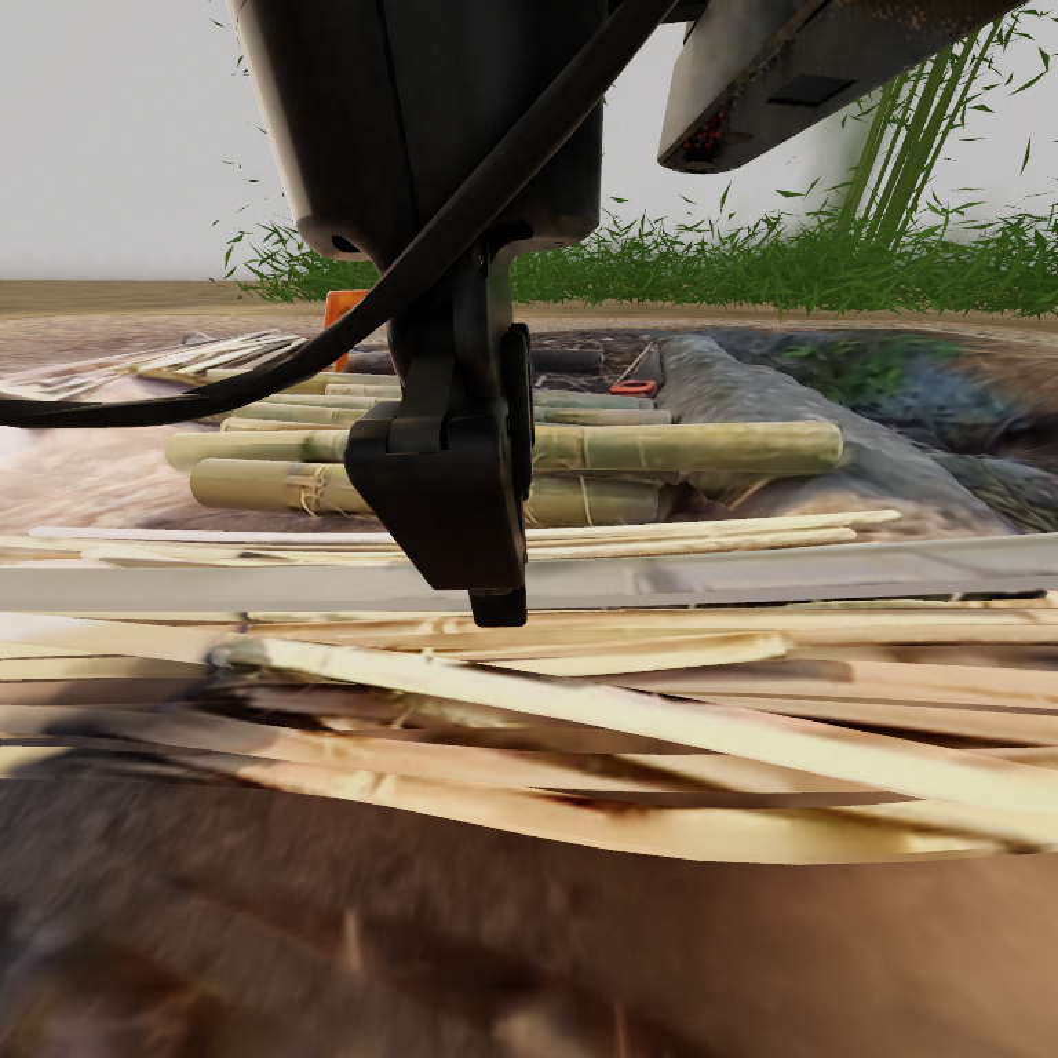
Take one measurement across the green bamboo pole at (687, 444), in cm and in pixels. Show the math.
Real size ≈ 6.3 cm
Edges: (687, 424), (687, 470)
Size in pixels = 470 - 424 = 46 px
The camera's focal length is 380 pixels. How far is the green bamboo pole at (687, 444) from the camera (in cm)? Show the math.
Distance = focal length · real size / size in pixels = 380 · 6.3 / 46 = 52.0 cm
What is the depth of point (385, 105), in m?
0.061
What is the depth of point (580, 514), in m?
0.532
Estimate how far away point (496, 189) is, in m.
0.061
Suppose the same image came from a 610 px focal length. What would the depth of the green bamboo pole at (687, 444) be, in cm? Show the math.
Distance = focal length · real size / size in pixels = 610 · 6.3 / 46 = 83.5 cm
